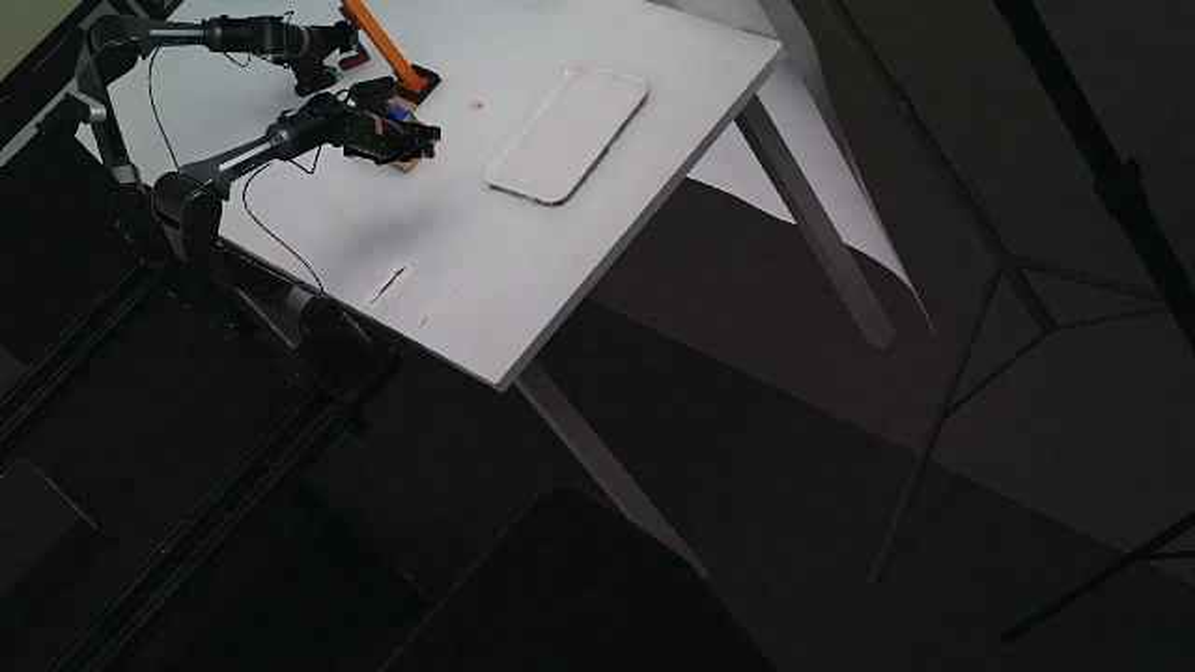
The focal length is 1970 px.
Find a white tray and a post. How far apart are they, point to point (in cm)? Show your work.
White tray: pixel (549, 172), depth ~ 308.7 cm
Post: pixel (374, 36), depth ~ 328.6 cm
Offset across the image ~ 38.5 cm
Depth offset = 328.6 - 308.7 = 19.9 cm
Total distance = sqrt(offset across the image**2 + depth offset**2) = sqrt(38.5**2 + 19.9**2) = 43.3 cm
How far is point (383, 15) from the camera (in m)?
3.577
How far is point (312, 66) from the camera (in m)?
3.346
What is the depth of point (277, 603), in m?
3.232
